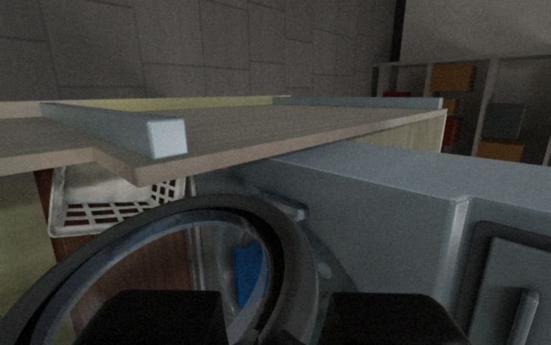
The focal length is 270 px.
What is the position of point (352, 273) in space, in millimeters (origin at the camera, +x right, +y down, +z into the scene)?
(71, 92, 246)

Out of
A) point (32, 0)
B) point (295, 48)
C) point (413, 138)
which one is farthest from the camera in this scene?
point (295, 48)

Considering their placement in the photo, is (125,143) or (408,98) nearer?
(125,143)

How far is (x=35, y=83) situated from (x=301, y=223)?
1.079m

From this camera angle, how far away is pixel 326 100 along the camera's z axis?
2.035 feet

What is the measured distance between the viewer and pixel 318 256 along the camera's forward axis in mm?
416

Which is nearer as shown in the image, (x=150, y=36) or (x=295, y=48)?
(x=150, y=36)

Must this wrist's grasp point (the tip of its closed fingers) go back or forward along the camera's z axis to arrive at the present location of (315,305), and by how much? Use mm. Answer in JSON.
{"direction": "forward", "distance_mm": 35}

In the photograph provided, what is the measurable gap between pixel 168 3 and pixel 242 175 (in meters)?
1.214

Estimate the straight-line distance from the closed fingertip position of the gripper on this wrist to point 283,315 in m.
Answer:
0.016

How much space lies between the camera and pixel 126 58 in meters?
1.109

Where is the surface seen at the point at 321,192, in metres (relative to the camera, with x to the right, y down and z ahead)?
(0.043, 0.019, 0.251)

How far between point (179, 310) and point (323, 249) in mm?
383

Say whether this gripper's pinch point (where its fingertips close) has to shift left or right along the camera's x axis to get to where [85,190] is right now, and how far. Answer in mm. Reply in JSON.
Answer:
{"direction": "left", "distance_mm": 245}

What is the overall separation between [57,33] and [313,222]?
118.2 centimetres

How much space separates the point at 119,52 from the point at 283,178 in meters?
1.141

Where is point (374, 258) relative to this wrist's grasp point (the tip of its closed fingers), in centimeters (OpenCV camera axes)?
(8.7, -1.5, 8.3)

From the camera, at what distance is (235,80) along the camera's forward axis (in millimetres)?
1513

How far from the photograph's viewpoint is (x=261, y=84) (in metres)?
1.654

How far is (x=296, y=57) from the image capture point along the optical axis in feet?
6.003

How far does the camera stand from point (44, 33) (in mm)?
920

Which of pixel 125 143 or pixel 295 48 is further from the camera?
pixel 295 48

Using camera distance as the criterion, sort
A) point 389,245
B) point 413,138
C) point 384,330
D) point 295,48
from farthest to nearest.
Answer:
point 295,48 → point 413,138 → point 389,245 → point 384,330

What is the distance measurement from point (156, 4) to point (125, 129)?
50.94 inches

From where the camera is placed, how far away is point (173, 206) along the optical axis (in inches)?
12.08

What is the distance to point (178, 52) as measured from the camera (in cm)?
125.5

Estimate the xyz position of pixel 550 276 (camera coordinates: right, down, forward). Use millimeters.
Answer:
(162, 61, 158)
